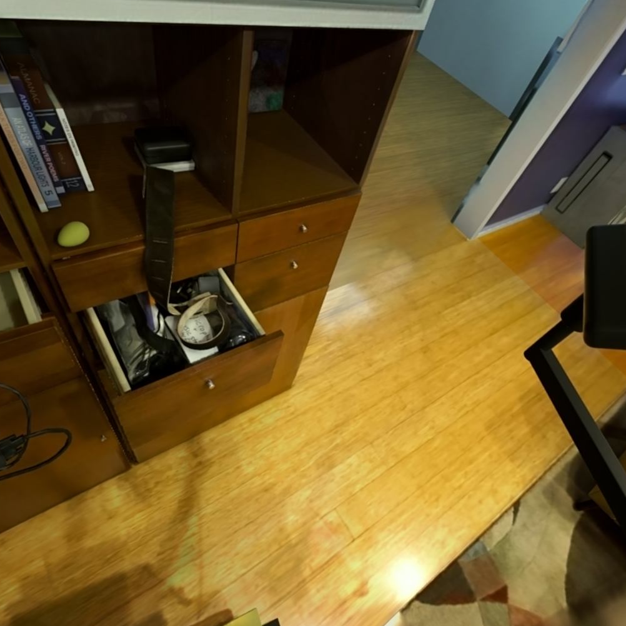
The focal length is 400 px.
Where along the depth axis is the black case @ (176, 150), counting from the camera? around 85.7cm
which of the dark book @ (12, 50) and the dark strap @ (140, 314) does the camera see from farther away the dark strap
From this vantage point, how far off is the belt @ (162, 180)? around 77.3cm
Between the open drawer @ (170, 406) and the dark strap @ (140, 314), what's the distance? around 19.7cm
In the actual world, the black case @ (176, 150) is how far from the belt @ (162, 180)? around 12.4cm
